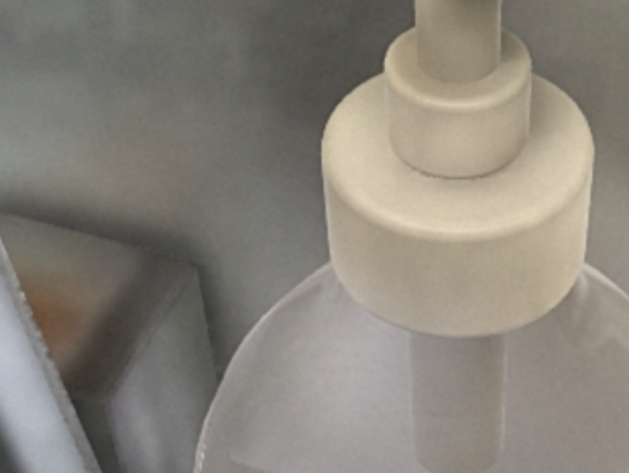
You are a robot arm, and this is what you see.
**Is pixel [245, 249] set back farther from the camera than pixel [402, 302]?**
yep

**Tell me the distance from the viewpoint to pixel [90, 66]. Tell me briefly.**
Relative to the camera, pixel [90, 66] sits at a depth of 27.1 centimeters.

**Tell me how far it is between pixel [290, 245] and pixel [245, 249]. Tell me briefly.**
The estimated distance from pixel [245, 249] to pixel [290, 245] is 1.1 centimeters.

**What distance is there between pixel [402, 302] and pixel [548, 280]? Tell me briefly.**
Measured point to point, pixel [402, 302] and pixel [548, 280] are 1.7 centimeters apart.

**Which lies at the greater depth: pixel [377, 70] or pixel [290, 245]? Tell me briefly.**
Between pixel [377, 70] and pixel [290, 245], the object deeper in the scene is pixel [290, 245].

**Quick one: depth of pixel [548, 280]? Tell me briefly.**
The camera is separated from pixel [548, 280] by 15.9 centimeters.

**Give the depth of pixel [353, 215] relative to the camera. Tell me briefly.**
Along the camera's viewing axis, pixel [353, 215] is 15.6 centimeters out.

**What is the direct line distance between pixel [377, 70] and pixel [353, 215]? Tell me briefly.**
Going straight from pixel [377, 70] to pixel [353, 215] covers 9.1 centimeters.

